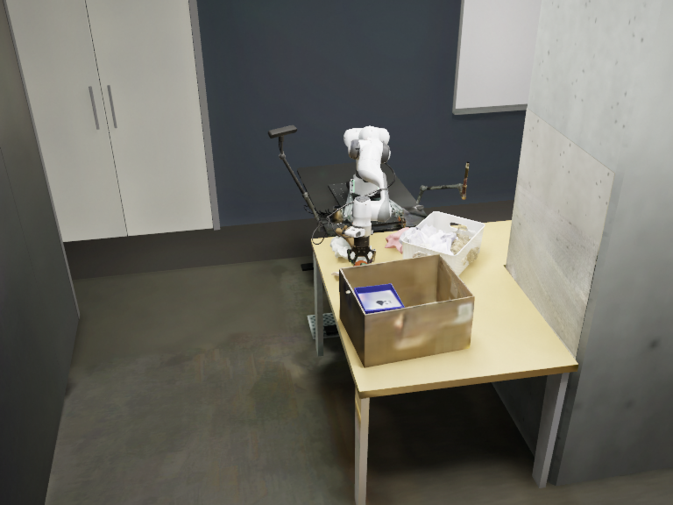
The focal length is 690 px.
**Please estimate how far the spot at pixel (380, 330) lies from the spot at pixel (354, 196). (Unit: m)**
~1.43 meters

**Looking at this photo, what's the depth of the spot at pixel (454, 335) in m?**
~2.80 meters

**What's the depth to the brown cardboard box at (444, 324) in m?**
~2.76 meters

